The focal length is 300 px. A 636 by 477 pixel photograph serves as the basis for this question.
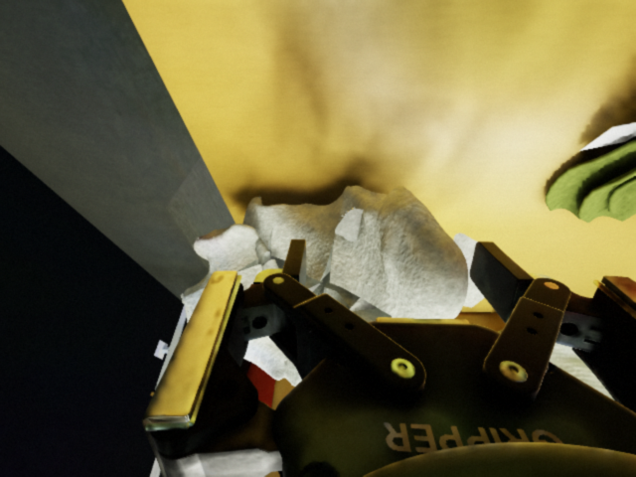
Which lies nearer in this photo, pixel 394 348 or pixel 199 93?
pixel 394 348

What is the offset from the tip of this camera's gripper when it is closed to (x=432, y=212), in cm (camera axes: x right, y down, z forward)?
(6.0, -2.3, 9.0)

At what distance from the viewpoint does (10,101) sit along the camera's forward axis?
107.6 centimetres

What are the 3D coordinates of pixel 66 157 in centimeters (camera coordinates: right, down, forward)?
(-107.2, -34.5, 128.5)

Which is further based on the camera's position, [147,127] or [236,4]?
[147,127]

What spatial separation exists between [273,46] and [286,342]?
0.148 meters

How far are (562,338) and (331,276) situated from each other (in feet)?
0.377

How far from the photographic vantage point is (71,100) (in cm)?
105.0

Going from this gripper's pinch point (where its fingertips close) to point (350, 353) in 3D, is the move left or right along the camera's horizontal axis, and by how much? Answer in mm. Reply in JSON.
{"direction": "left", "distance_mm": 29}

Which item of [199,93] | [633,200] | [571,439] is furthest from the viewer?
[633,200]

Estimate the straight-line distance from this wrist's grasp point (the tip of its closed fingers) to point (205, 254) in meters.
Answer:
0.128

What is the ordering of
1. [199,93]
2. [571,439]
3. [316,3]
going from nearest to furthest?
[571,439] → [316,3] → [199,93]

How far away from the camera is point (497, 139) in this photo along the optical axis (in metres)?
0.194

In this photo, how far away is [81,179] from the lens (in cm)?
139.5

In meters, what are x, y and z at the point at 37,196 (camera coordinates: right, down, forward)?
(-1.313, -0.197, 1.412)

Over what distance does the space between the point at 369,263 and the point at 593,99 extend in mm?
154

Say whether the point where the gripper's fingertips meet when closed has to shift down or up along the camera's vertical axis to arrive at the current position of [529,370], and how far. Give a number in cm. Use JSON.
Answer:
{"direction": "down", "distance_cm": 3.0}

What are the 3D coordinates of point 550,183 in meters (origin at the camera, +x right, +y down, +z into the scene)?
(0.169, -0.040, 0.220)

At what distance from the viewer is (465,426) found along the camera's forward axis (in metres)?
0.065

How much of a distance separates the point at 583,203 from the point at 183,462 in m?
0.264

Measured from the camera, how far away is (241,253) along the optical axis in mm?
221

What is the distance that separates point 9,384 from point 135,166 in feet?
3.619

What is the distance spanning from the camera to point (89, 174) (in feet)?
4.465

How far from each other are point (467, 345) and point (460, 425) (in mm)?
25

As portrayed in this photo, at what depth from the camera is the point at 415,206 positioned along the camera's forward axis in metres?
0.141

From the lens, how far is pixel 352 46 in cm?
15.6

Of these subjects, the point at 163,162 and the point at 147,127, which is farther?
the point at 163,162
